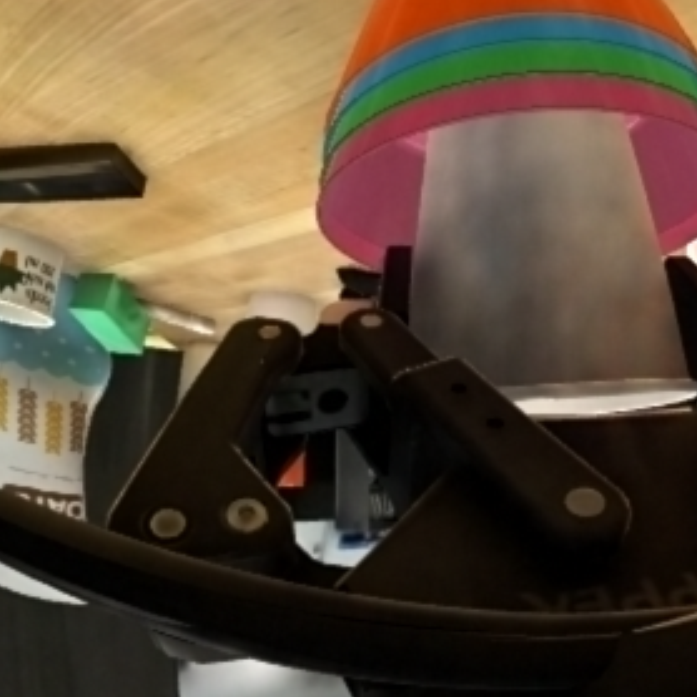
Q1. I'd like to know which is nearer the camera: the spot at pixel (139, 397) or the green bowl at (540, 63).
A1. green bowl at (540, 63)

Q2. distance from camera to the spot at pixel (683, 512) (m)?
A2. 0.073

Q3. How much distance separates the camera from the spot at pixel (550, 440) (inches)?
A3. 3.1

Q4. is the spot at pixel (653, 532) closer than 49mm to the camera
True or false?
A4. false

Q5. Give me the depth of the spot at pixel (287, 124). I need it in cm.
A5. 25.0

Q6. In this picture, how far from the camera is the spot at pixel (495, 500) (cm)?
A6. 7.6

